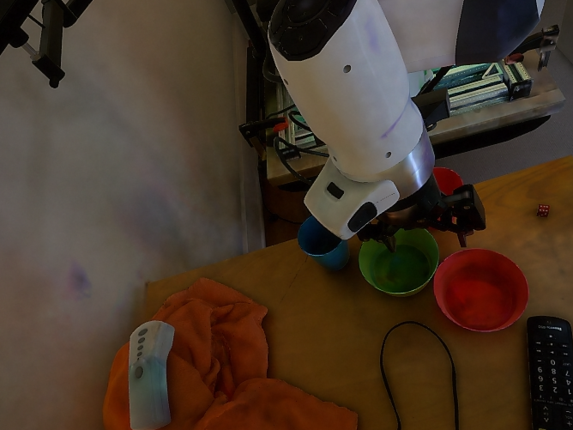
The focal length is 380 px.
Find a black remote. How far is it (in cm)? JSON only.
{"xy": [543, 348], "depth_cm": 47.3}
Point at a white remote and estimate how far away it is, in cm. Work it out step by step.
Pixel: (149, 356)
Opposite edges: (128, 375), (166, 377)
Span in the image = √((166 - 128)² + (377 - 375)²) = 38 px
True span ≈ 4.7 cm
Depth = focal length · true span / span in the image = 380 · 4.7 / 38 = 47.0 cm
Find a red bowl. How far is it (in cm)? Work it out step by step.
Pixel: (477, 291)
Opposite edges: (467, 328), (493, 251)
Span in the image = √((493 - 467)² + (328 - 251)²) = 81 px
True span ≈ 11.4 cm
Depth = focal length · true span / span in the image = 380 · 11.4 / 81 = 53.5 cm
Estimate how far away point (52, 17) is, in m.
0.594
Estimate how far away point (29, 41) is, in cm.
71.9
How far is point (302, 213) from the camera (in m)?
1.680
